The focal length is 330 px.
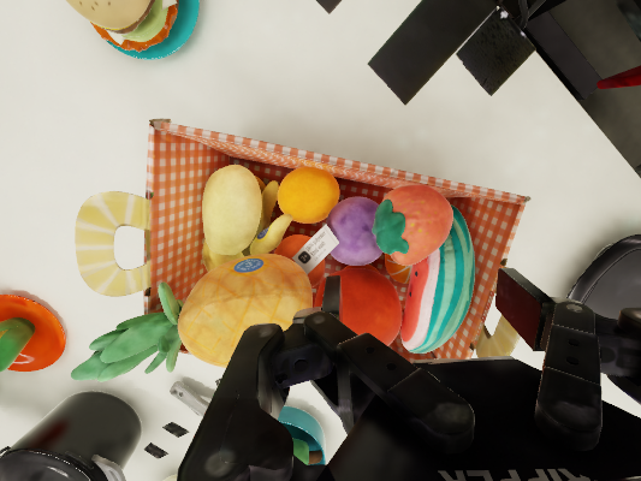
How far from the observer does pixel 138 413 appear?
432 mm

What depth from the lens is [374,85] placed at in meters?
0.293

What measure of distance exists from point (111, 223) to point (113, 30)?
0.145m

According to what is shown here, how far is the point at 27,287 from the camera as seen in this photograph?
38.1cm

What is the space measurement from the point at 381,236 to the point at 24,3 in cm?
35.8

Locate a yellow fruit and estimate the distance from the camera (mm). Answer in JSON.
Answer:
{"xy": [249, 232], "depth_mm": 278}

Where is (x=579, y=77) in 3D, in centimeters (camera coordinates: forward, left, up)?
(90.7, -75.7, 47.6)

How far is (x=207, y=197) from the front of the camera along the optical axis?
268mm

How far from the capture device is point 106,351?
23.3 centimetres

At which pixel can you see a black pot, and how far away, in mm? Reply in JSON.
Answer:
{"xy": [79, 432], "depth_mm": 367}

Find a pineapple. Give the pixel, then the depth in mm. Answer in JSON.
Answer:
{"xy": [214, 324], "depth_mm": 225}

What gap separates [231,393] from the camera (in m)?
0.086

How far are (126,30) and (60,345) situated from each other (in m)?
0.350

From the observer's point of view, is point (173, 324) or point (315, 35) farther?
point (315, 35)

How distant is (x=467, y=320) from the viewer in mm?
265

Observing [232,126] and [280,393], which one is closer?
[280,393]

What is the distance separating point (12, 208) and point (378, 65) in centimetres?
38.9

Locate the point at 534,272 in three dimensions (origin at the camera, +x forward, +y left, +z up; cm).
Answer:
(34.1, -23.3, -3.4)

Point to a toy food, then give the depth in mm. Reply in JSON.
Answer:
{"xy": [143, 30], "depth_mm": 261}

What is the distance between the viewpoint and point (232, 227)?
269 millimetres

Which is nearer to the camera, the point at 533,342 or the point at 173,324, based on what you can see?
the point at 533,342

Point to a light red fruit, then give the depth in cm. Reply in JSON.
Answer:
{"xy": [414, 217], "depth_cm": 20.4}
